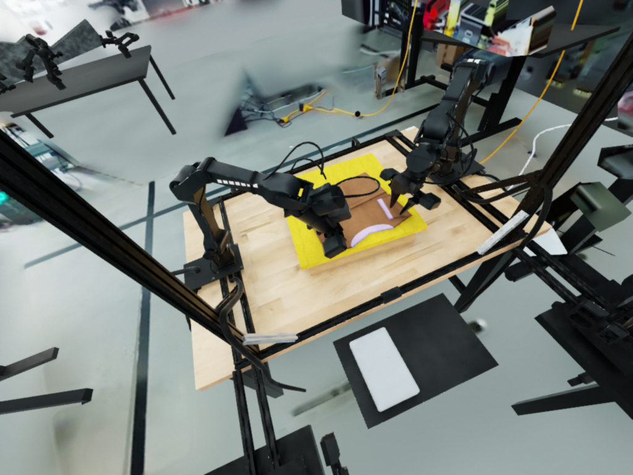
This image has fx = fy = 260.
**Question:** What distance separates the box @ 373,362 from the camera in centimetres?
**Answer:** 66.6

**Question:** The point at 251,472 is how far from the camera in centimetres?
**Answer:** 58.3

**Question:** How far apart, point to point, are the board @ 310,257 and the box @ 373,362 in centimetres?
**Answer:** 34.0

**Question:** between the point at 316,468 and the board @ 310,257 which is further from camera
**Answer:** board @ 310,257

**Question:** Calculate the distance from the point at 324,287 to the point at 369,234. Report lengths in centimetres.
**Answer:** 22.7

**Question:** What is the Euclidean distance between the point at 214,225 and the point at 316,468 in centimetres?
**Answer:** 66.4

